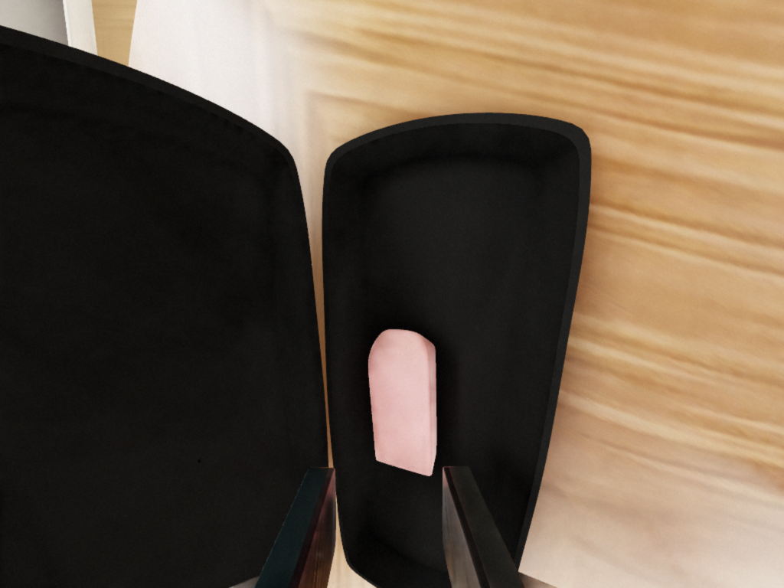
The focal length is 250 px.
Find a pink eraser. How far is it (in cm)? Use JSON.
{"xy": [406, 383], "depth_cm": 7.7}
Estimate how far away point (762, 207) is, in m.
0.062
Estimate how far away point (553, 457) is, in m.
0.091
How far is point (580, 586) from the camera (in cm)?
10.3
